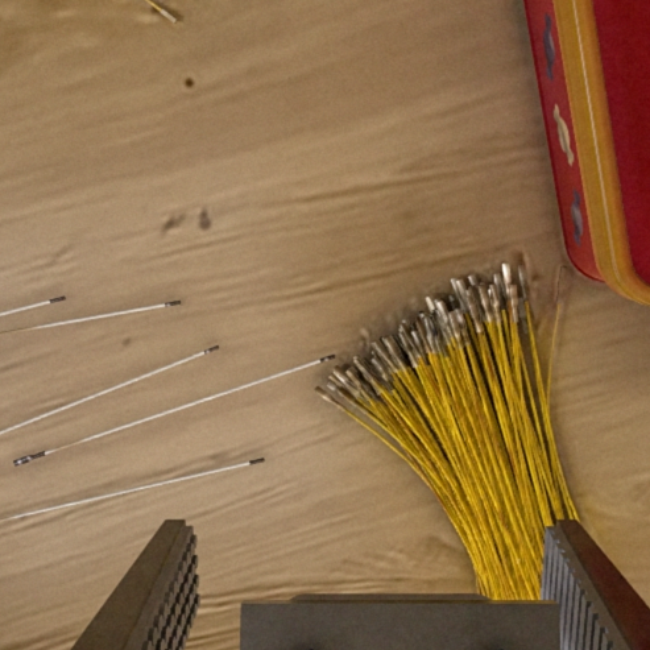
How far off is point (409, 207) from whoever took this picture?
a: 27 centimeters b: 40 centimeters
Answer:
a: 27 centimeters
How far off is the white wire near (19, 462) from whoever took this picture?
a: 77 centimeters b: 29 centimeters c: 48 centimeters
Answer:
b: 29 centimeters
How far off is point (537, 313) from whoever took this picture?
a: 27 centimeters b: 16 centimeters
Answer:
a: 27 centimeters
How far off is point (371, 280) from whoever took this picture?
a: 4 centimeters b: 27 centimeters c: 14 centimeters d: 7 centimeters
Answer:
b: 27 centimeters
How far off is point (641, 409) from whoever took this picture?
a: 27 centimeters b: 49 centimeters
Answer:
a: 27 centimeters
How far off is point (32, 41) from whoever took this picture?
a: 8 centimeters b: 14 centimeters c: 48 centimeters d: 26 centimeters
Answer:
d: 26 centimeters
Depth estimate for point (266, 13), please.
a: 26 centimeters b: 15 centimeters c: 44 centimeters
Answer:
a: 26 centimeters
